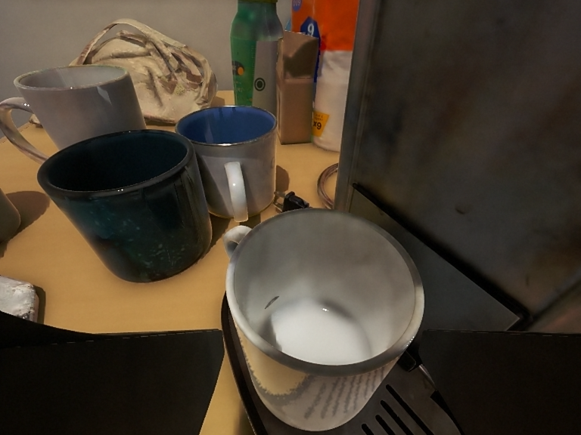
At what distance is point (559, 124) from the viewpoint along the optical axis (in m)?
0.074

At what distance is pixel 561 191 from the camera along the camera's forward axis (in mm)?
78

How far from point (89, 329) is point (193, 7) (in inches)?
23.94

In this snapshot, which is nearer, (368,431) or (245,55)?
(368,431)

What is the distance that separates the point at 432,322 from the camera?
0.138m

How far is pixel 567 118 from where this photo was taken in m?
0.072

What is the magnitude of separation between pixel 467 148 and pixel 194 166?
0.579 ft

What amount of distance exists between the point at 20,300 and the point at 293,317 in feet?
0.663

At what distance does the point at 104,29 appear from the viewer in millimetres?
464

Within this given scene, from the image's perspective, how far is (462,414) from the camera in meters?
0.076

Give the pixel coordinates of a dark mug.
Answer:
[147,207]

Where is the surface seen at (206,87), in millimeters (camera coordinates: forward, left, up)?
(488, 153, 239)

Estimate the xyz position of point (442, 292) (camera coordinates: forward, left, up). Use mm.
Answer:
(125, -71, -35)

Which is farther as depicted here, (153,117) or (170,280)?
(153,117)

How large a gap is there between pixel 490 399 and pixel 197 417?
7.6 centimetres

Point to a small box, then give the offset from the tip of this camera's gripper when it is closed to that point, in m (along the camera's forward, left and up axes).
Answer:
(297, 90), offset (0.272, 0.002, 0.224)

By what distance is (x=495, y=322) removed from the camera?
0.348 ft

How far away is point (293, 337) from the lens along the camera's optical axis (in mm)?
165

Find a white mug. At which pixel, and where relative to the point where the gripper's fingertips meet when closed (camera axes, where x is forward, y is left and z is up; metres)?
(339, 340), offset (0.064, -0.018, -0.030)

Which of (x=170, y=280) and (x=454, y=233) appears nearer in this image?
(x=454, y=233)

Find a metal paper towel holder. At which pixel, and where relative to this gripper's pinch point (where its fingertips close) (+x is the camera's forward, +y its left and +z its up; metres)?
[321,178], offset (0.230, -0.026, 0.094)
